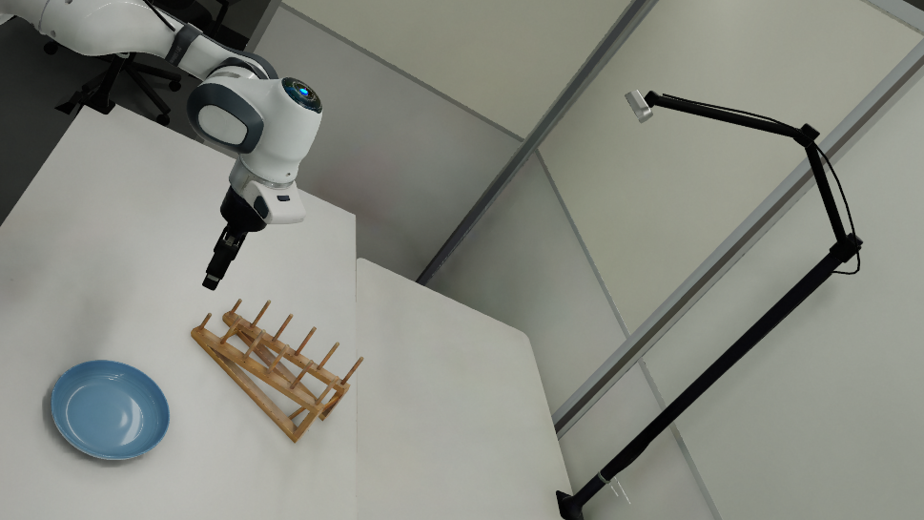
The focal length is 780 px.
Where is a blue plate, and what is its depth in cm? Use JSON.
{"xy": [109, 406], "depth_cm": 133.3}
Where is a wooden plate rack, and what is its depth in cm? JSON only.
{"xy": [280, 383], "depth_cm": 150.1}
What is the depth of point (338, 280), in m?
2.009
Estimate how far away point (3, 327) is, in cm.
134.6
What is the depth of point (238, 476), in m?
1.374
